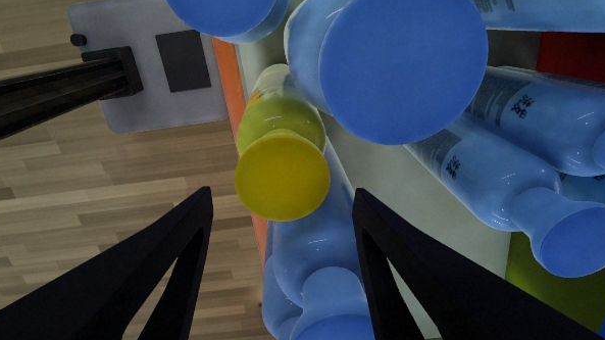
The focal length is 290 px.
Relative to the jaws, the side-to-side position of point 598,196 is twenty-one centimetres right.
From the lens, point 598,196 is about nineteen centimetres away.
